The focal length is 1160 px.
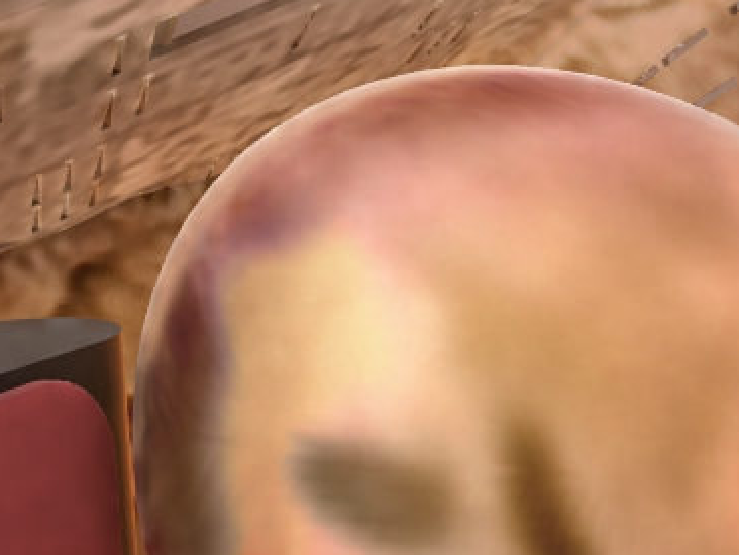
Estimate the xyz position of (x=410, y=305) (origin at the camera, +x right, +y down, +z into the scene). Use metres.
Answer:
(0.004, 0.002, 0.098)

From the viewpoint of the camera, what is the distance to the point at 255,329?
10.3 cm

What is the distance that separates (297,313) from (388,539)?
2.0cm

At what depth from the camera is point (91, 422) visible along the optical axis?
0.365ft

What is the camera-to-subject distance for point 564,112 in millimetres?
106

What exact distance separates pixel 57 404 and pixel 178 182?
32.8 centimetres

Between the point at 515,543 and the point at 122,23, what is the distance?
0.189 meters

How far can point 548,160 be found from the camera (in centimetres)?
10.2

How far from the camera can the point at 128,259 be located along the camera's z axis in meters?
0.420

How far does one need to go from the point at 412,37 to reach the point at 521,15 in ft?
0.252

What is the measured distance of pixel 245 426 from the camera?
10.3 cm

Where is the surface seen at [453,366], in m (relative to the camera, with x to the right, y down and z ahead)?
(0.007, 0.007, 0.097)

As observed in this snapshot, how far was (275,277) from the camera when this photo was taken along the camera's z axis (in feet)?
0.336

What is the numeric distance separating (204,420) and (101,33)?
16.9 cm

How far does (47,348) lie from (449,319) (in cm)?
4.2

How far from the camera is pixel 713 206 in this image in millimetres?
103

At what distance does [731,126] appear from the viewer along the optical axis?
115mm

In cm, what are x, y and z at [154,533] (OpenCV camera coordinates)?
(-2.0, 2.4, 11.3)
